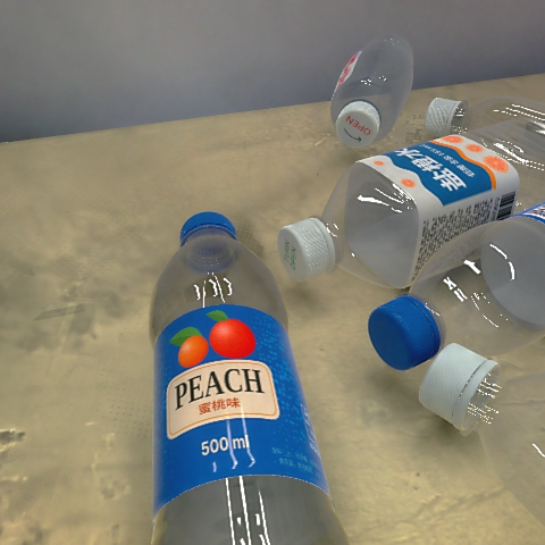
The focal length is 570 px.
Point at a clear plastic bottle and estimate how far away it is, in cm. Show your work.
Position in the image: (374, 81)
Edges: (343, 69), (407, 99)
Span in pixels = √((407 − 343)² + (99 − 69)²) = 71 px
True span ≈ 5.8 cm
Depth = focal length × true span ÷ span in pixels = 570 × 5.8 ÷ 71 = 46.6 cm
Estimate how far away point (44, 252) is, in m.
0.345
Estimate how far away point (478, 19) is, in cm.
57.3
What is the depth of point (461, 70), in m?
0.603
